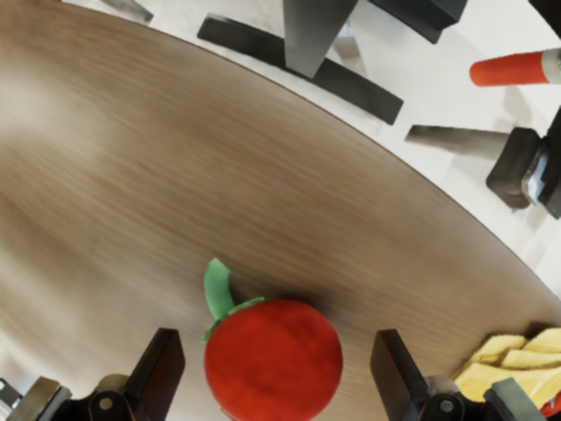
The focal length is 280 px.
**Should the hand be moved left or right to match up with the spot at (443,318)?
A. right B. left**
A

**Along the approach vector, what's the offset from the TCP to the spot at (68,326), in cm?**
1.3 cm

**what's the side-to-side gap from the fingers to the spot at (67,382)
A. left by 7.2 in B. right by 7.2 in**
A

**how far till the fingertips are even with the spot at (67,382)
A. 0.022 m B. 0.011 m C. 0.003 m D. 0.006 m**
A

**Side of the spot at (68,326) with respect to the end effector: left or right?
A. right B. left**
B

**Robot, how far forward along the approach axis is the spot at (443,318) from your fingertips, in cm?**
0.7 cm

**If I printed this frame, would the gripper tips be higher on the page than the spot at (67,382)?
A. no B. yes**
B

